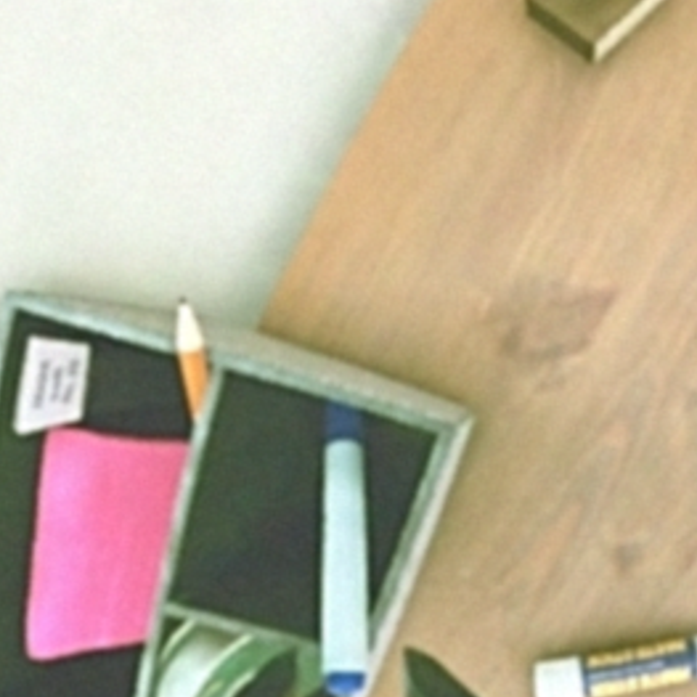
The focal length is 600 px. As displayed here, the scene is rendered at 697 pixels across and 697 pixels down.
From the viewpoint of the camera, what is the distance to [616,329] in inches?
9.32

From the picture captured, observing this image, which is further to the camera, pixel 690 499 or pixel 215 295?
pixel 215 295

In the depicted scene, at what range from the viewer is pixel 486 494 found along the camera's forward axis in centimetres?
25.1

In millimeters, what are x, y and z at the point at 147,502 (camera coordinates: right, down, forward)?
(-84, 62, 233)

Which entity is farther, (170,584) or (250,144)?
(250,144)

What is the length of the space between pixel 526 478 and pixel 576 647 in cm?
8.3

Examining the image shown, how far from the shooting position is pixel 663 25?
0.232 meters

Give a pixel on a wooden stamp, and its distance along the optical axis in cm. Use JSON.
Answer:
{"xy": [592, 17], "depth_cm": 22.2}

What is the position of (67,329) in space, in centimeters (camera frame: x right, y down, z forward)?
(-9.9, -0.9, 19.9)

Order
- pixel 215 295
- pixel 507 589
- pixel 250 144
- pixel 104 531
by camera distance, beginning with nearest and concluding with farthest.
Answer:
pixel 104 531 → pixel 507 589 → pixel 250 144 → pixel 215 295

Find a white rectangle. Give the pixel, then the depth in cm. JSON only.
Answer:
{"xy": [78, 380], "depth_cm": 19.9}

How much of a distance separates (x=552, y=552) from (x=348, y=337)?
132 mm

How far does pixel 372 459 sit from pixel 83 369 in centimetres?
13.0

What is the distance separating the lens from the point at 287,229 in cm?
33.7

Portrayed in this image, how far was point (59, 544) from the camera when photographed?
0.676 feet

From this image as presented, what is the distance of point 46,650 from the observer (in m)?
0.206

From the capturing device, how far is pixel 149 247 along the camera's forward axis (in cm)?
24.1

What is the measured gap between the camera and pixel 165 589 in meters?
0.181

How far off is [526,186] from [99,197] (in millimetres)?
173

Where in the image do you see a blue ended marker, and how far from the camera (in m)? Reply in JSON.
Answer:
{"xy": [340, 544], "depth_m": 0.202}
